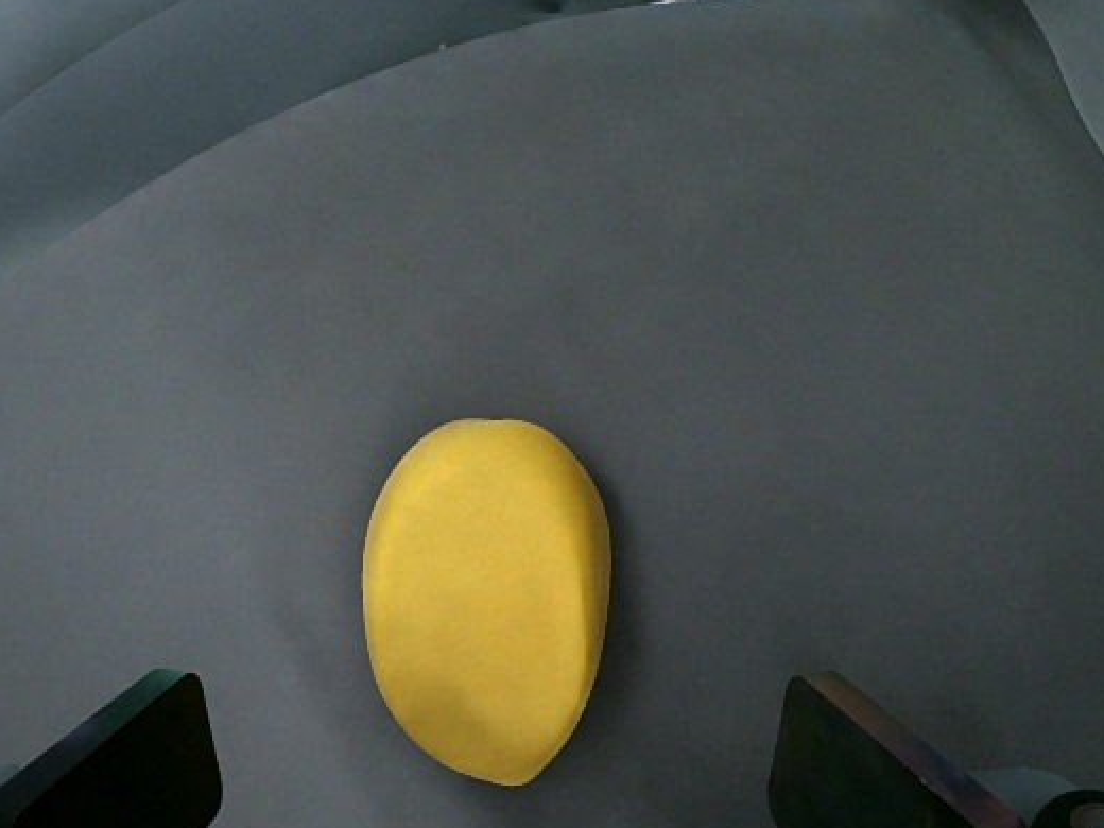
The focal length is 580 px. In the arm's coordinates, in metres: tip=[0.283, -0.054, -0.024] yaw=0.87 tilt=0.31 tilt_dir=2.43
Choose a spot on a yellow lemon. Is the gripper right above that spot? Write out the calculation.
Yellow lemon: pixel (493, 646)
Going straight down, the gripper lands at: (490, 685)
Offset right in the picture ≈ 0.001 m
Offset up in the picture ≈ 0.008 m
Picture right, in the arm's axes = (cos(yaw), sin(yaw)) = (cos(0.87), sin(0.87)) = (0.645, 0.764)
Picture up, in the arm's axes = (-sin(yaw), cos(yaw)) = (-0.764, 0.645)
Move = offset right · picture right + offset up · picture up = 0.001 · (0.645, 0.764) + 0.008 · (-0.764, 0.645) = (-0.005, 0.006) m
New position = tip + move = (0.283, -0.054) + (-0.005, 0.006) = (0.278, -0.048) m
Distance to move = √((-0.005)² + 0.006²) = 0.008 m
Lined up (within 0.02 m)? 0.008 < 0.02, so yes
